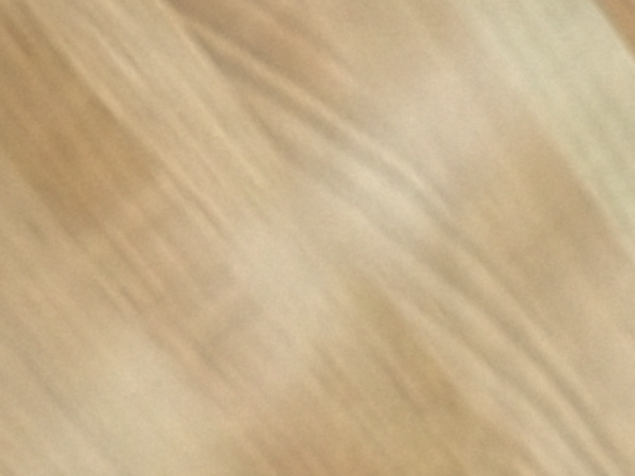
- point 349,155 depth estimate: 19.7 cm
- point 162,457 observed depth: 22.4 cm
- depth of point 22,90: 20.4 cm
- point 349,155 to point 106,372 straight line: 8.1 cm
